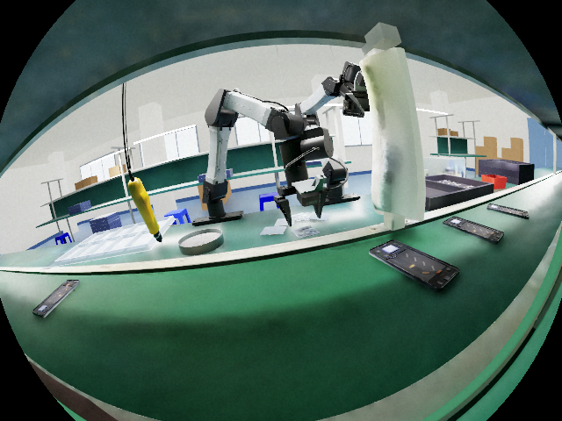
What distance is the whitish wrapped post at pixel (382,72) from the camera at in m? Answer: The whitish wrapped post at pixel (382,72) sits about 0.312 m away.
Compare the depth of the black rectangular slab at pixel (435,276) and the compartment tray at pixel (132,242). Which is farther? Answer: I think the compartment tray.
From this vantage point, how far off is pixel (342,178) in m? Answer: About 0.727 m from the camera.
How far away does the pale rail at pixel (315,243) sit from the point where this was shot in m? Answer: Somewhere near 0.441 m.
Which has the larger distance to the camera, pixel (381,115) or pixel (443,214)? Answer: I'd go with pixel (443,214).
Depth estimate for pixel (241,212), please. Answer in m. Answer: Depth: 0.750 m.
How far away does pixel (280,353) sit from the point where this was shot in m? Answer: 0.192 m or so.
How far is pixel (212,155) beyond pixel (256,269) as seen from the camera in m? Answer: That's about 0.243 m.
